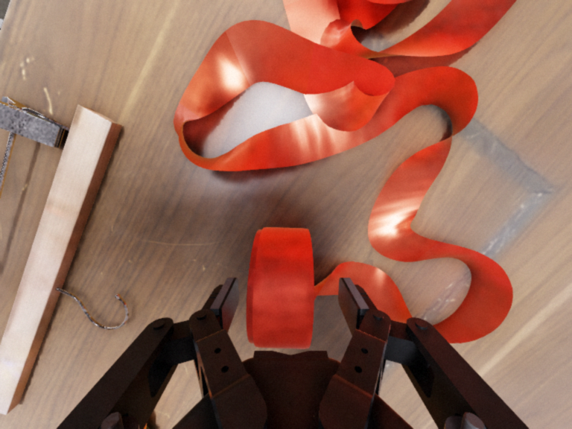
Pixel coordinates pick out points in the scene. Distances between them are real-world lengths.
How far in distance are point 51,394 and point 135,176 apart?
287 mm

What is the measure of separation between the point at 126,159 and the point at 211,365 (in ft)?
0.624

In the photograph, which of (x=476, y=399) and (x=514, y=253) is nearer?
(x=476, y=399)

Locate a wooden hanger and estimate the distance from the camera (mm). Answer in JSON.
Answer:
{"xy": [39, 281], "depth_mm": 188}

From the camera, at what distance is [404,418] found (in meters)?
0.236

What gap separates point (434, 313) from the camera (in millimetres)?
208

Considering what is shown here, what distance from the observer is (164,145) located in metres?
0.176

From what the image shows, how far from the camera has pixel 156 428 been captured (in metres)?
0.241

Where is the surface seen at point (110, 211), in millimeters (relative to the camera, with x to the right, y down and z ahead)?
(-167, -3, 188)

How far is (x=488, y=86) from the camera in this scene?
0.541 ft

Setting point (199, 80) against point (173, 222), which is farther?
point (173, 222)

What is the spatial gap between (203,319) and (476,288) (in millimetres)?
248

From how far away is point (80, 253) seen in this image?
0.196 m

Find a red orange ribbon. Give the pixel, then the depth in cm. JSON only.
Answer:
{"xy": [355, 105], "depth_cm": 14.9}

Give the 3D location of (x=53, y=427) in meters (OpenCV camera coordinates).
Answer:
(-0.286, 0.262, 0.242)

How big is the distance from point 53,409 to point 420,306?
0.442 m

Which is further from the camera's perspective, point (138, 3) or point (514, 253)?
point (514, 253)

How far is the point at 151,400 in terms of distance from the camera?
81 millimetres

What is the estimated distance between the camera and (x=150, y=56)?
0.531 feet
